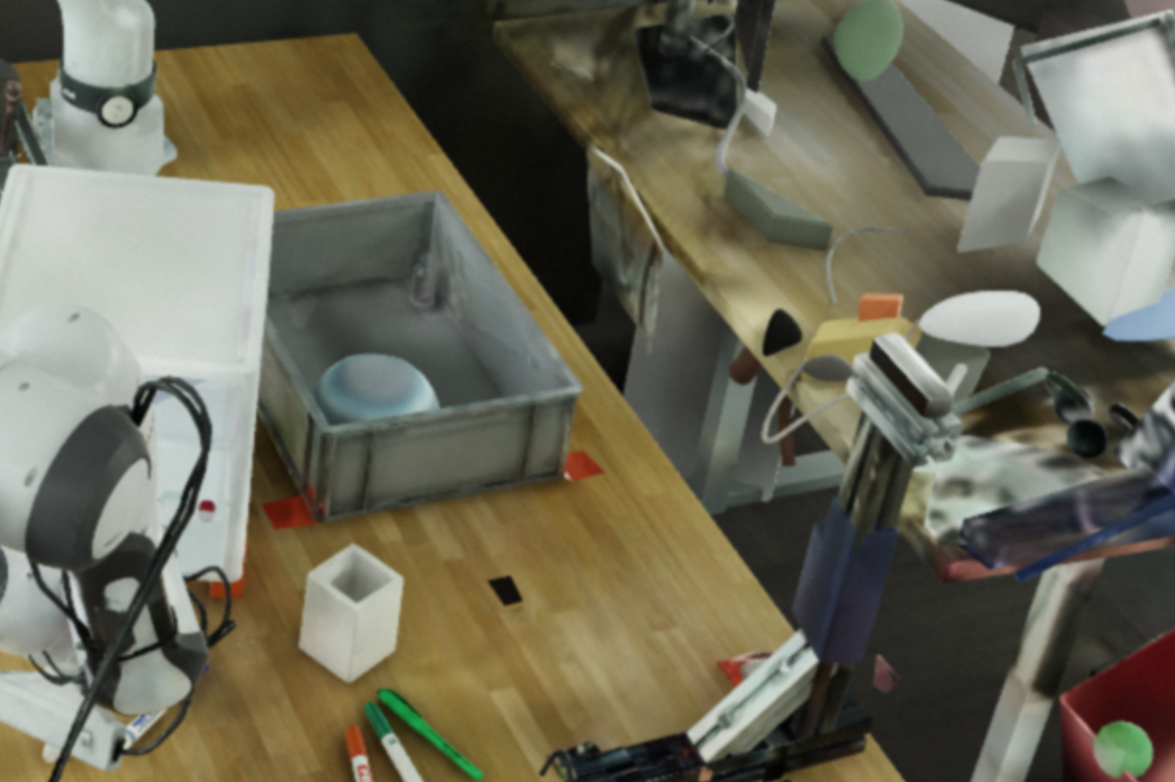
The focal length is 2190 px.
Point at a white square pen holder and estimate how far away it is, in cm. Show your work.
Location: (368, 594)
Opposite edges: (343, 679), (359, 547)
Size in the image = √((359 − 343)² + (679 − 547)²) = 133 px
Physical size ≈ 12.5 cm
Distance = focal length × physical size / size in the image = 2190 × 12.5 / 133 = 205.8 cm
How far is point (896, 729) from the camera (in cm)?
315.3
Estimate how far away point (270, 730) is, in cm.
202.7
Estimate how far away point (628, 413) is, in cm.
248.0
